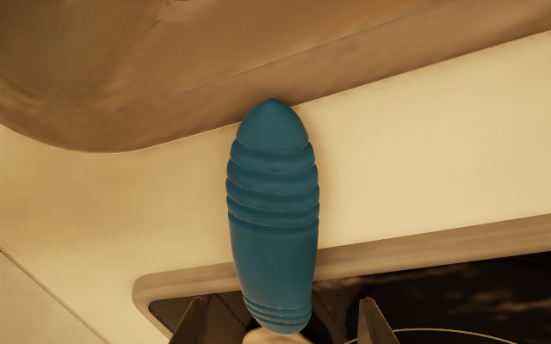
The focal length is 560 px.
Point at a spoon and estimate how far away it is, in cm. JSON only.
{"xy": [267, 160], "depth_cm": 12.1}
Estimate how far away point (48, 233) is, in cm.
18.6
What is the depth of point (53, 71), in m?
0.151
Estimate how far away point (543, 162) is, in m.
0.124
